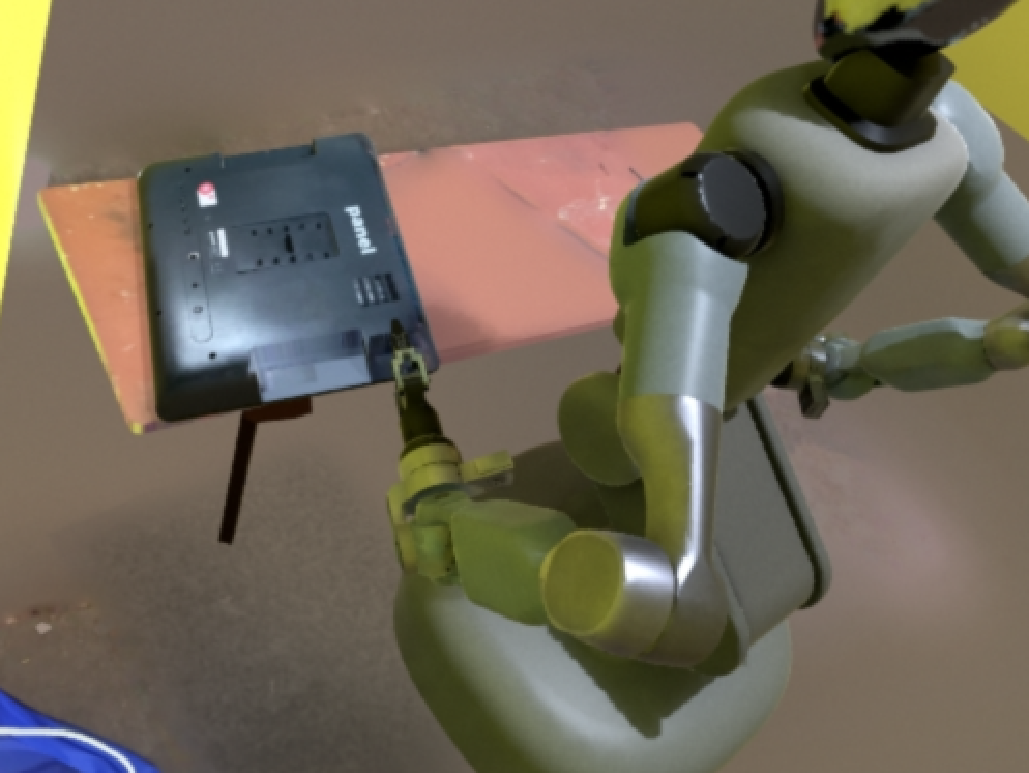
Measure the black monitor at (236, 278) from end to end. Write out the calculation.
Actual size: about 34.4 cm
Endpoints: (145, 295), (405, 247)
Size in pixels = sqrt((405 - 145)^2 + (295 - 247)^2) = 264 px
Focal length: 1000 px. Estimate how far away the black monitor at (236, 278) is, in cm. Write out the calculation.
Distance from the camera = focal length * actual size / size in pixels = 1000 * 34.4 / 264 = 130.3 cm
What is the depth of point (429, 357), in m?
1.253
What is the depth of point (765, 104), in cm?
93.9
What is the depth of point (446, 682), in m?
1.422
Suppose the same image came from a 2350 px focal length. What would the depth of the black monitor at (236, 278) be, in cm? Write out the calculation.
Distance from the camera = focal length * actual size / size in pixels = 2350 * 34.4 / 264 = 306.2 cm
